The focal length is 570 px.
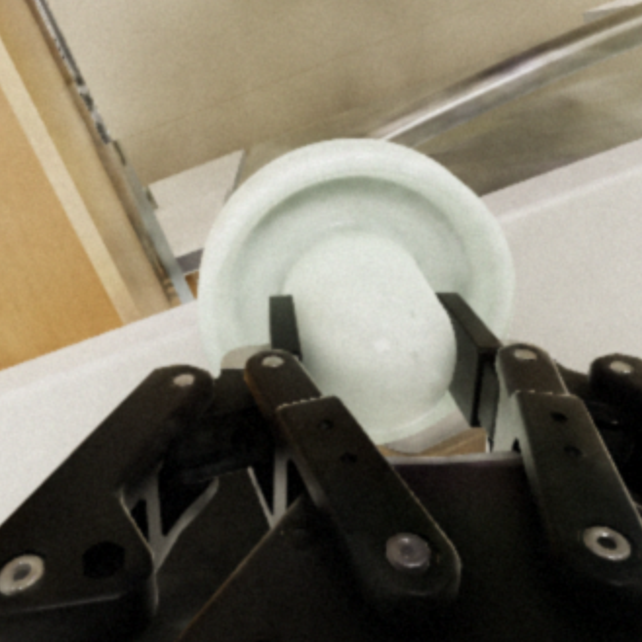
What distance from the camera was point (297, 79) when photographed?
101.4cm

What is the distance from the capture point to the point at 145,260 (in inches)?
15.28

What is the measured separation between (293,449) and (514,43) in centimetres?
113.7

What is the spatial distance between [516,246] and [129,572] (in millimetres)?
235

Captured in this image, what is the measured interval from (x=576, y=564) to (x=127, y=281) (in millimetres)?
315

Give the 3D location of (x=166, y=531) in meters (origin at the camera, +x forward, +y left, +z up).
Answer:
(0.111, 0.029, -0.038)

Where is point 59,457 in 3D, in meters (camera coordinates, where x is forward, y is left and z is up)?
(0.298, 0.134, -0.066)

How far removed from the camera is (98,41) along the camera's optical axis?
95.7cm

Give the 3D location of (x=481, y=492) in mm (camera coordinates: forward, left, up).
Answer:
(93, -24, -25)

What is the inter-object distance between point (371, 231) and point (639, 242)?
0.17 metres

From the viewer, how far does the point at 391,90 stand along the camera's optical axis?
1.04 metres

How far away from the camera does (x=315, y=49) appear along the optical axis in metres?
0.99

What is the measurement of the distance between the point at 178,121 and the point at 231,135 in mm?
102

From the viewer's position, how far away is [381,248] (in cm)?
16.5

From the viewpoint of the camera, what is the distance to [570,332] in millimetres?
291

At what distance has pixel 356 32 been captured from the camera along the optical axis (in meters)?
0.99

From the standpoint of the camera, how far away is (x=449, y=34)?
1.00 meters
